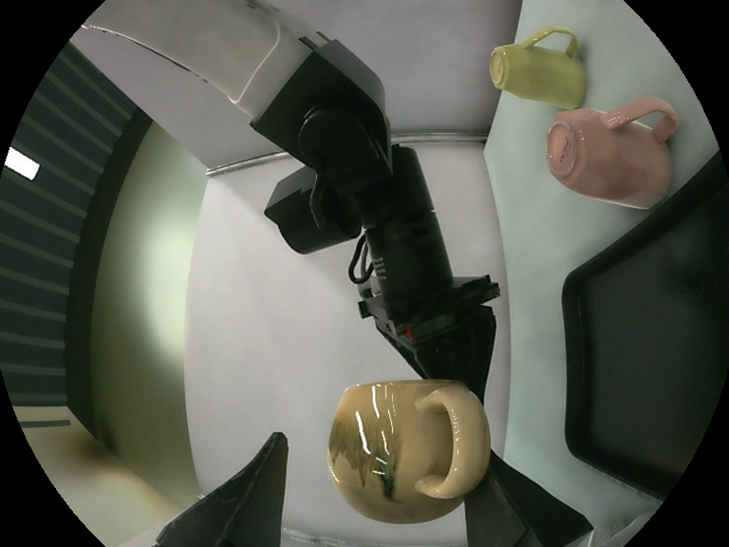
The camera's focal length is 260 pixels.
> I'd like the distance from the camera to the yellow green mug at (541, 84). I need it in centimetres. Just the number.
19.4
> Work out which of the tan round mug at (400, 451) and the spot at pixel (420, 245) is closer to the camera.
tan round mug at (400, 451)
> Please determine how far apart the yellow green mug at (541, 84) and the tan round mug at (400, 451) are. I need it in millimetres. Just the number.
369
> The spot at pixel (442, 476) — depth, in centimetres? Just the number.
9.4
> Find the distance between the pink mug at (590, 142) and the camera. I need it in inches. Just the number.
4.6
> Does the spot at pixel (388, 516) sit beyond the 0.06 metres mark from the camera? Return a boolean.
True
